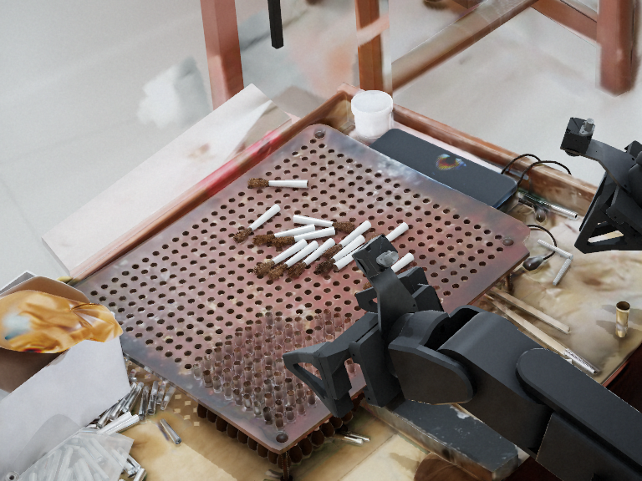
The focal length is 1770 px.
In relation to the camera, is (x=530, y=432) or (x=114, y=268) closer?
(x=530, y=432)

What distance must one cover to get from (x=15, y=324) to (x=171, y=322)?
19.0 centimetres

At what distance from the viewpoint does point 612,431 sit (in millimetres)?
1377

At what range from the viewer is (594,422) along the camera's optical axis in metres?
1.381

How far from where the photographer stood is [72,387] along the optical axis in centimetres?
166.7

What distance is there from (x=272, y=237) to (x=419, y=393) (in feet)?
1.282

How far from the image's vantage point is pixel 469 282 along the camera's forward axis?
175.1 centimetres

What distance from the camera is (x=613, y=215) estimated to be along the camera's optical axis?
5.453 feet

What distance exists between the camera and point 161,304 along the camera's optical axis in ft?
5.780

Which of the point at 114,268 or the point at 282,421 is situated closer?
the point at 282,421

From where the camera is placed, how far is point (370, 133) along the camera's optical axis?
2.005 m

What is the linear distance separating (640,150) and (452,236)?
0.213m

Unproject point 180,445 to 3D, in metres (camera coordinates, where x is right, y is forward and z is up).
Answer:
(-0.134, 1.684, -0.195)

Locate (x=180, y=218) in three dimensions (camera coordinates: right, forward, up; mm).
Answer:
(-149, 1871, 23)

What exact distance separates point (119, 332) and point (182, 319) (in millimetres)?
164

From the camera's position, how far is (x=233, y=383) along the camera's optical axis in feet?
5.462

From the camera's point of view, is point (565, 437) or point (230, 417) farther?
point (230, 417)
